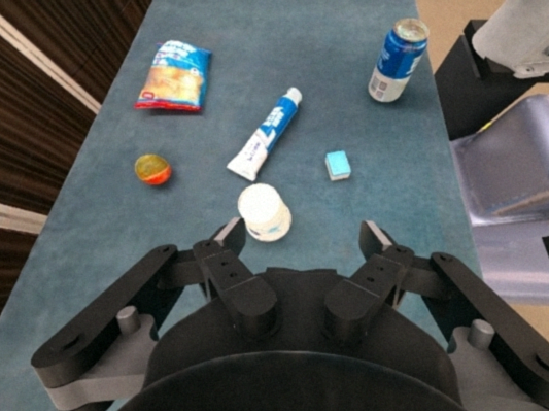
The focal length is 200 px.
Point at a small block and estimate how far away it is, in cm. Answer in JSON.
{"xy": [341, 165], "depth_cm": 33.3}
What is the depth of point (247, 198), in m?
0.258
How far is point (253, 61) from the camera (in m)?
0.453
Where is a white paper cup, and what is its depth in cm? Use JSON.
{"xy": [266, 211], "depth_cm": 25.2}
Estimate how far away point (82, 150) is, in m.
0.379
